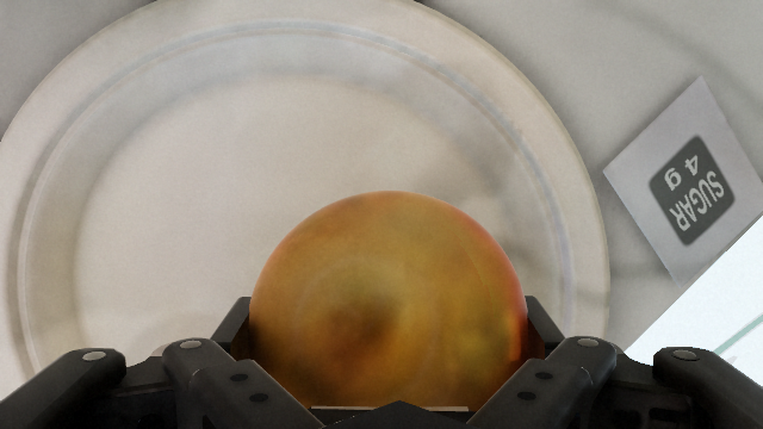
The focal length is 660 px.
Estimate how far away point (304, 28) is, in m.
0.212
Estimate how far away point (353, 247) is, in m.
0.157
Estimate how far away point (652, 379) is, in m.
0.137
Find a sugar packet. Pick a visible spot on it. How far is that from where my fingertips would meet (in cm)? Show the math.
Where the fingertips would meet: at (387, 321), depth ≈ 19.6 cm
Sugar packet: at (659, 180), depth ≈ 23.2 cm
Ahead = object depth - fingertip depth = 23.2 - 19.6 = 3.6 cm
Right of the fingertips ≈ 9.6 cm
Down from the fingertips ≈ -4.4 cm
Distance = sqrt(ahead^2 + right^2 + down^2) = sqrt(3.6^2 + 9.6^2 + (-4.4)^2) = 11.2 cm
